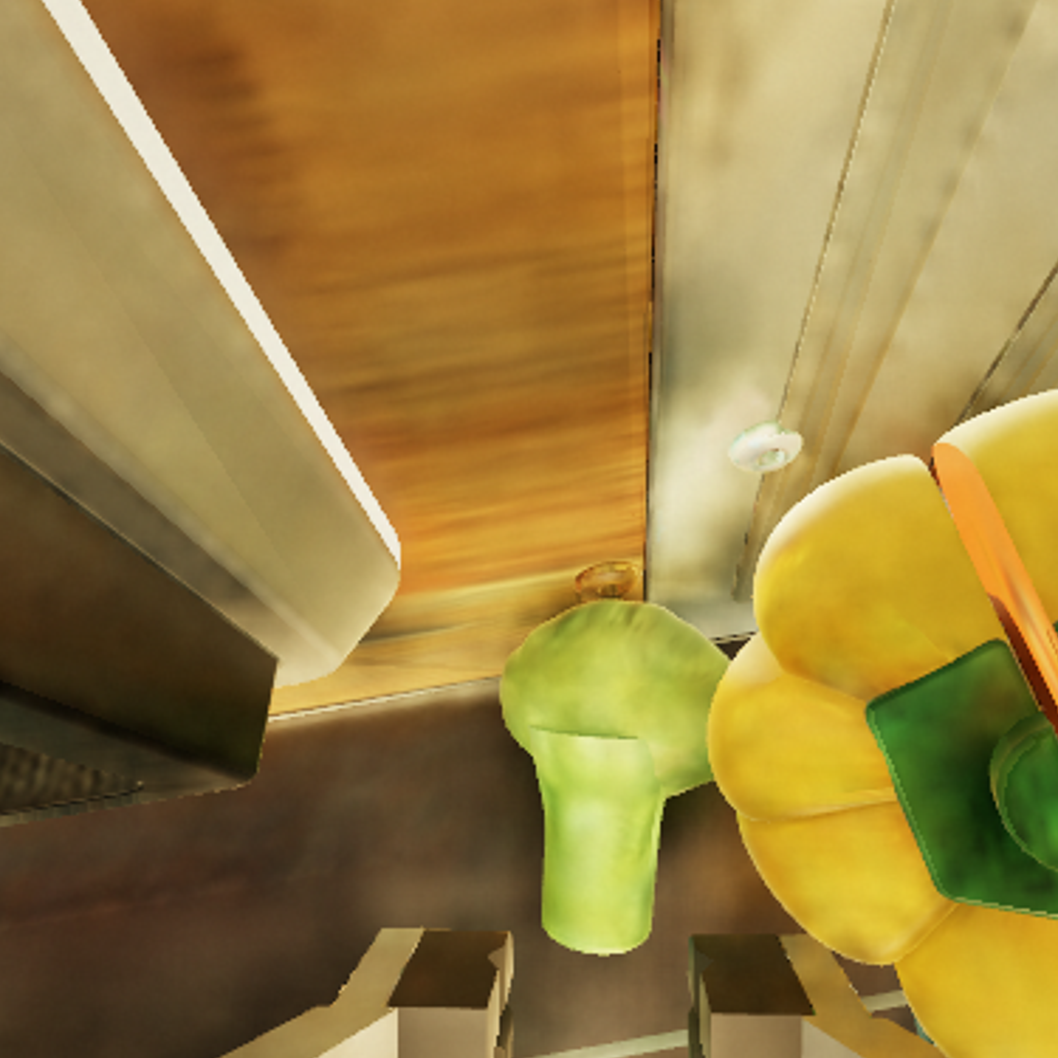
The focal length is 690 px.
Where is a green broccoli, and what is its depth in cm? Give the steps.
Pixel: (607, 701)
Edges: (574, 947), (625, 601)
Size in pixels = √((625 − 574)² + (947 − 601)²) = 350 px
Actual size ≈ 4.0 cm
Distance = focal length × actual size / size in pixels = 690 × 4.0 / 350 = 7.9 cm
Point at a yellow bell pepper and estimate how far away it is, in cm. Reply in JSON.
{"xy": [938, 830], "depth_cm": 4.3}
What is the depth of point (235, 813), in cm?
10.1
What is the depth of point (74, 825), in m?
0.102
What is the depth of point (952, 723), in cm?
4.3
